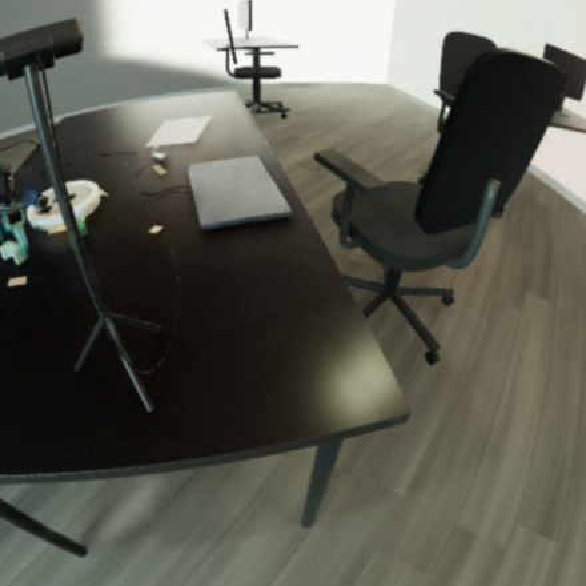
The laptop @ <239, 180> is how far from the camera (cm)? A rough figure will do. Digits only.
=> 82
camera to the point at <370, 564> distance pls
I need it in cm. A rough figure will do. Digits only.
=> 87
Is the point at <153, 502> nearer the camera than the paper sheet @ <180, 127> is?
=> yes
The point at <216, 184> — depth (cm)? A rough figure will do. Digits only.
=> 80
